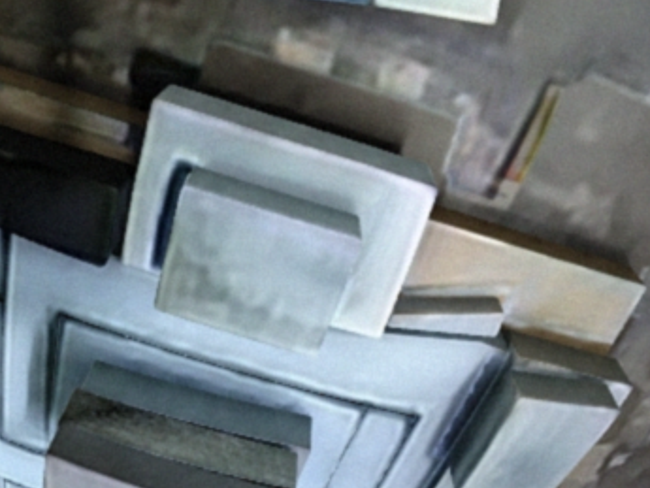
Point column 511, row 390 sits 198 millimetres from the camera.
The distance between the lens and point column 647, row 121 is 198 millimetres.
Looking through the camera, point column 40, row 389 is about 218 millimetres away.
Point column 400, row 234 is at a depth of 179 millimetres.
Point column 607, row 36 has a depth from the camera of 184 millimetres.
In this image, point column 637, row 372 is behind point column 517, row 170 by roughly 44 millimetres.
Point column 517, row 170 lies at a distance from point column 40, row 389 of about 194 millimetres.
